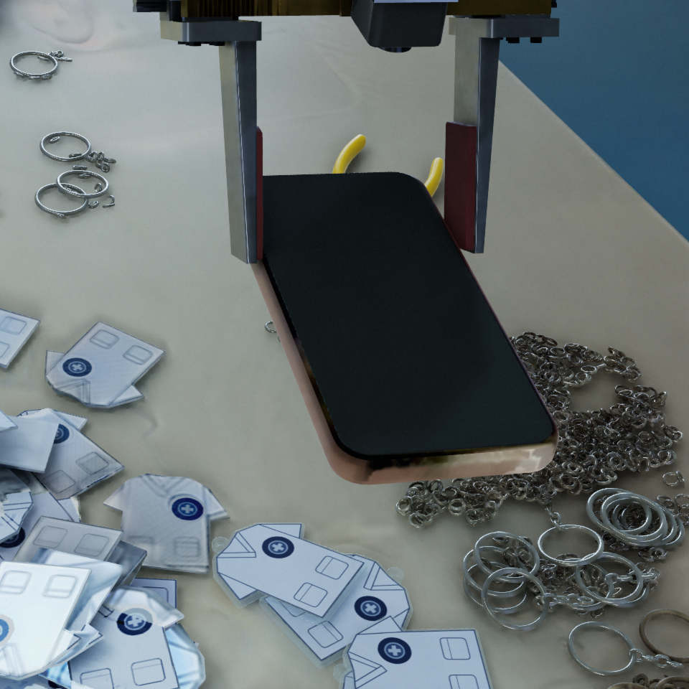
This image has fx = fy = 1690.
What's the white plastic tag at (252,566)'s width? Answer in centimeters. Roughly is fine. Reply in plain English.

Close to 5cm.

